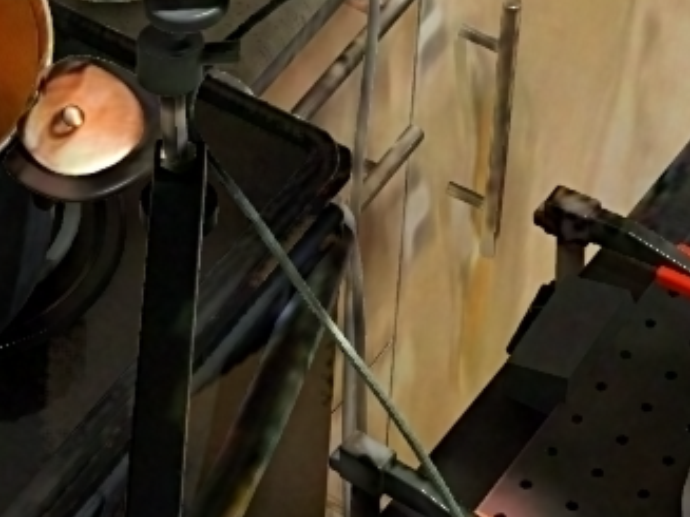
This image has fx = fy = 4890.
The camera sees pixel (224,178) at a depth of 1.89 metres.
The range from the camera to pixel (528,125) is 2.99 metres.
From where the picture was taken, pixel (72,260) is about 2.29 metres away.
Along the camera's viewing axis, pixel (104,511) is 2.25 metres out.
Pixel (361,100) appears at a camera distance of 2.55 metres.
